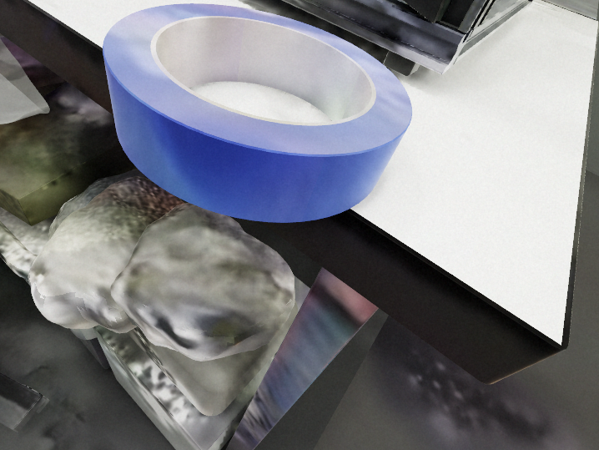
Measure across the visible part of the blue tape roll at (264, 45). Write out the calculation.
Actual span ~ 8.1 cm
Edge pixels: (107, 79), (395, 151)
Apparent span = sqrt((395 - 107)**2 + (151 - 79)**2) = 297 px
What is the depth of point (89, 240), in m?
0.385
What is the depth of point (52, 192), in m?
0.492
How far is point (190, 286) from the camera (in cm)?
34.6
